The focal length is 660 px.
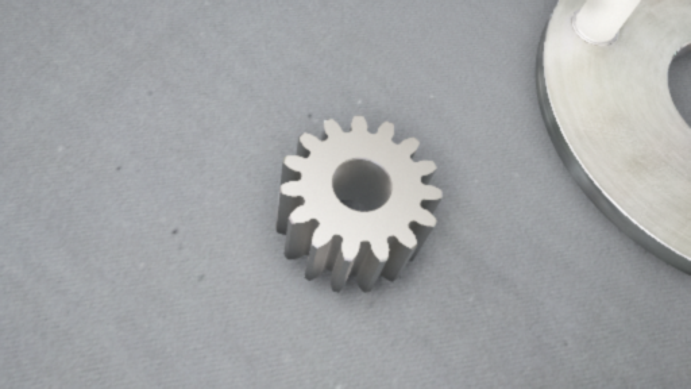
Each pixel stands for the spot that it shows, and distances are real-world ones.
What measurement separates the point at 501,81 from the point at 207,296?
120mm

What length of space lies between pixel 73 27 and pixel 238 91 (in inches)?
2.23

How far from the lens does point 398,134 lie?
8.15 inches

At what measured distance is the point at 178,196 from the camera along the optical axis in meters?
0.19

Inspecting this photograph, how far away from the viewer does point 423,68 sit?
22.0 centimetres

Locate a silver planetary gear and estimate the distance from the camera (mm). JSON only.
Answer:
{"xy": [373, 181], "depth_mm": 180}

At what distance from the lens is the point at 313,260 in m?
0.17

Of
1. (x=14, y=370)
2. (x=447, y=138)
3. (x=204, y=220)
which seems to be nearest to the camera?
(x=14, y=370)

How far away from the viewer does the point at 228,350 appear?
0.17 m

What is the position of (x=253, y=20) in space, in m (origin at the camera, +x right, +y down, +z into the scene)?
(-0.031, -0.058, 0.219)

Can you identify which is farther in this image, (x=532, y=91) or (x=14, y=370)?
(x=532, y=91)

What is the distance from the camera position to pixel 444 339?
179mm

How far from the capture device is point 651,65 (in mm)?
223

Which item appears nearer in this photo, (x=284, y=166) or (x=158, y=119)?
(x=284, y=166)

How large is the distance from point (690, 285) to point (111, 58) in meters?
0.19

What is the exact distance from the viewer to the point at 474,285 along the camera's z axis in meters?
0.19

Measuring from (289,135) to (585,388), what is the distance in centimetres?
11.1

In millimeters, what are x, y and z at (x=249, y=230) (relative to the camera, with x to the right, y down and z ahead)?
(-27, 10, 186)
